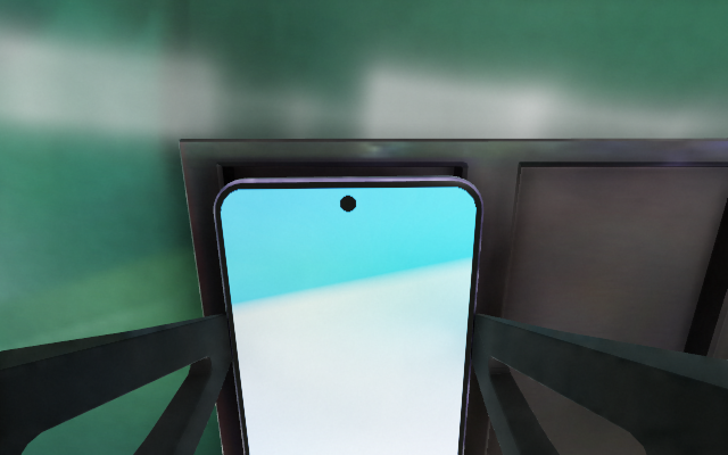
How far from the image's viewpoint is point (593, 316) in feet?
0.425

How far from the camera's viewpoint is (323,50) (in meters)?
0.115

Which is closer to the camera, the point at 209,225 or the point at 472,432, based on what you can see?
the point at 209,225

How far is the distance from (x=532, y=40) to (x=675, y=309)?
0.388 feet

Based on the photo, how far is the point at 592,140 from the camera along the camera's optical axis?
104 millimetres

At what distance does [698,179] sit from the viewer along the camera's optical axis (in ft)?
0.378

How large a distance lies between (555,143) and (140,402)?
20.8 cm

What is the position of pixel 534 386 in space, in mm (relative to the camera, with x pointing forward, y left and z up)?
(138, -72, -68)

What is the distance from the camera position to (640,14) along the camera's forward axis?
11.2 centimetres

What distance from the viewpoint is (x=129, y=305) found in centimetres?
14.2

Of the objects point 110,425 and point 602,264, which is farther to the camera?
point 110,425

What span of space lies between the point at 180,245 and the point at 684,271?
20.0cm

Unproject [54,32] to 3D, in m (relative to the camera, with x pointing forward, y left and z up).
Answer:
(0.115, 0.110, 0.069)

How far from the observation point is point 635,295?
0.416 feet

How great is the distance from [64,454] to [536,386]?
9.07 inches

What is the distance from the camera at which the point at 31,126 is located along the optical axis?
12.3 centimetres

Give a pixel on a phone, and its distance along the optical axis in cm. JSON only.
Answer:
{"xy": [360, 352], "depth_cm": 10.0}
